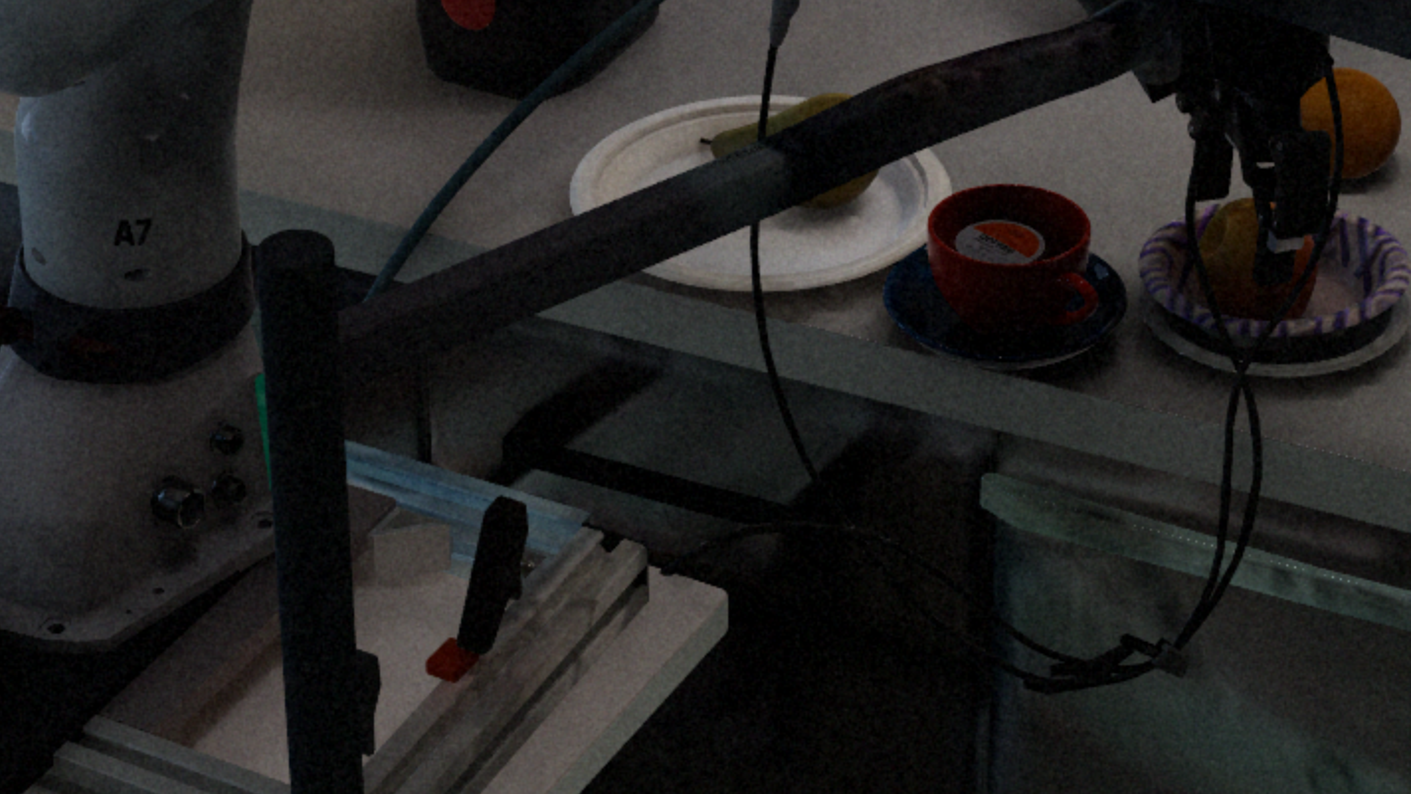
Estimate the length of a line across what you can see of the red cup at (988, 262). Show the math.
True size ≈ 8.9 cm
Edge pixels: (930, 269), (1090, 252)
Apparent size = √((1090 − 930)² + (269 − 252)²) = 161 px
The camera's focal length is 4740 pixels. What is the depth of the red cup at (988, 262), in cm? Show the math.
Distance from the camera = focal length × true size / apparent size = 4740 × 8.9 / 161 = 262.0 cm
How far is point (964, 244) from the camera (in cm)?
265.0
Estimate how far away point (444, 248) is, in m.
2.787
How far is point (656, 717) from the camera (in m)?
2.895
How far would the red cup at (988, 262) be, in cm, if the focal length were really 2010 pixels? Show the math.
Distance from the camera = focal length × true size / apparent size = 2010 × 8.9 / 161 = 111.1 cm
